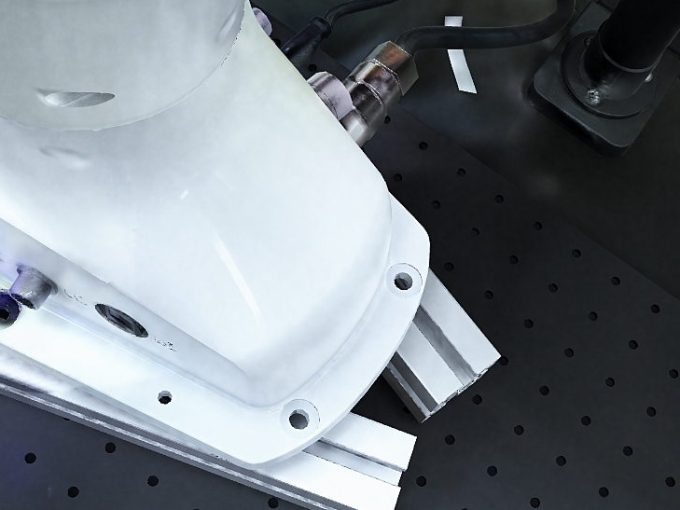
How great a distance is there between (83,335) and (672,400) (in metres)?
0.30

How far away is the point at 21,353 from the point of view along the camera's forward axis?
0.42m

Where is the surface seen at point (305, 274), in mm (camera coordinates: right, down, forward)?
(-13, 7, 386)

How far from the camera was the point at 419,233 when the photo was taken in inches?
18.52

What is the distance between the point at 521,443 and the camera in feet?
1.65

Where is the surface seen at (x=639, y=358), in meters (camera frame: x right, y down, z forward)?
(0.156, 0.054, 0.530)

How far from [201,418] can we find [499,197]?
22.1 centimetres

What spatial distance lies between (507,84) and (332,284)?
10.00 inches

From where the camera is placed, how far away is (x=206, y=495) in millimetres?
473

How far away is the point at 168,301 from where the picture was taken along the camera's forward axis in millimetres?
371

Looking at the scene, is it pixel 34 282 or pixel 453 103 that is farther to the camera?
pixel 453 103

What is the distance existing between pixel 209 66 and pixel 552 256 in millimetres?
276

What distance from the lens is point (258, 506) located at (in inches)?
18.69

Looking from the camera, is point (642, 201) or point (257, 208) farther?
point (642, 201)

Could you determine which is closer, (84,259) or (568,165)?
(84,259)

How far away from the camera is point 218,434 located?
421 mm

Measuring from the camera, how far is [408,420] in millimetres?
500
